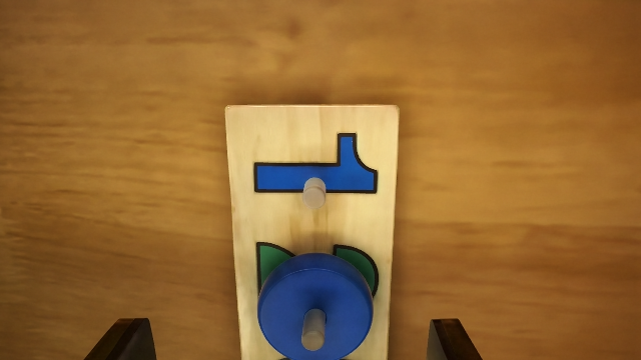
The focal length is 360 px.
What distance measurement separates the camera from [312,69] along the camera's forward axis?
0.118 meters

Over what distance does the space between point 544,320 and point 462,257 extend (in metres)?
0.045

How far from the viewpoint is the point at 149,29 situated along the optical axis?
0.115 meters

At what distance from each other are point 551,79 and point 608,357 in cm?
11.7

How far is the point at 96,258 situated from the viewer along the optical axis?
0.135m

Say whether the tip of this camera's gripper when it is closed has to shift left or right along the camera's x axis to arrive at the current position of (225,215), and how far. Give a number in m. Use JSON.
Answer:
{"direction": "left", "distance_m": 0.027}

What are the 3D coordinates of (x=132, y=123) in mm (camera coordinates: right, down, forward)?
(-64, -19, 122)

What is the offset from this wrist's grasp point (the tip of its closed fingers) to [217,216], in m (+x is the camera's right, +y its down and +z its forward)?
(-0.030, -0.029, 0.030)

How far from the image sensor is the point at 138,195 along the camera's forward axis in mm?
129

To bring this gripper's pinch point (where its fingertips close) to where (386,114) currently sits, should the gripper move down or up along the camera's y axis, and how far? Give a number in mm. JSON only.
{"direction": "up", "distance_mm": 62}

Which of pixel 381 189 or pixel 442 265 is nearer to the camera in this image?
pixel 381 189

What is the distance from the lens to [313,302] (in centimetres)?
11.5

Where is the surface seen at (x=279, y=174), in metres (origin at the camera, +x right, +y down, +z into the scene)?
(-0.013, -0.002, 0.115)

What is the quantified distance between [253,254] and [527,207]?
0.325ft

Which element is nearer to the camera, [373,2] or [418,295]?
[373,2]

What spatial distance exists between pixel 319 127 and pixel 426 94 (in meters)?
0.039

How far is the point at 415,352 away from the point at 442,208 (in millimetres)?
62

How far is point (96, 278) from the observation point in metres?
0.138

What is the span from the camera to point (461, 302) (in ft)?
0.461

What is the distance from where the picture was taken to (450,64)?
0.386 ft

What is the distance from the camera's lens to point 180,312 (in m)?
0.142

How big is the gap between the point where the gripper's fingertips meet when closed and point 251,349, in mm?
40

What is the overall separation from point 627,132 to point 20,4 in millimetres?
203

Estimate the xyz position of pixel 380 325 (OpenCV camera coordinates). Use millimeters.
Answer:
(21, 52, 129)

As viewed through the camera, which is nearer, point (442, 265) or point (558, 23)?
point (558, 23)
